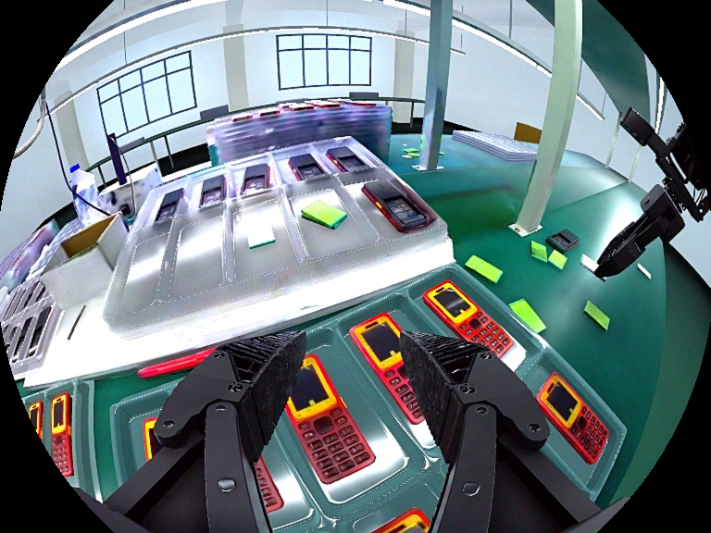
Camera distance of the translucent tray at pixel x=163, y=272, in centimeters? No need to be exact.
The depth is 24 cm.
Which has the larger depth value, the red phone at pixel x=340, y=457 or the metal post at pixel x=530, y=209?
The metal post, it's more distant.
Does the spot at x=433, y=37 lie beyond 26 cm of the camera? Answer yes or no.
yes
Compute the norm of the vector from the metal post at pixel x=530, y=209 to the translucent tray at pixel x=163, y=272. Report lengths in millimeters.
I get 627 mm.
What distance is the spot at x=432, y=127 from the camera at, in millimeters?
About 585 mm from the camera.
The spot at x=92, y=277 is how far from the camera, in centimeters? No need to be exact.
Roughly 24 cm from the viewpoint.
